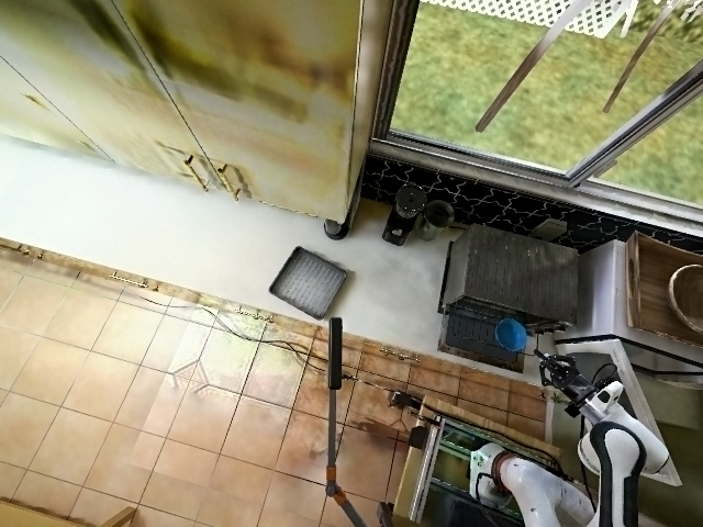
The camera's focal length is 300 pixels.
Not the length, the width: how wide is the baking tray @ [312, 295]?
0.265 m.
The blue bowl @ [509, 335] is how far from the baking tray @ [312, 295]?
0.798 m.
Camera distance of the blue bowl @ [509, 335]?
1.150 m.
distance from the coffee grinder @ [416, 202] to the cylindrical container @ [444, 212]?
0.203 m.
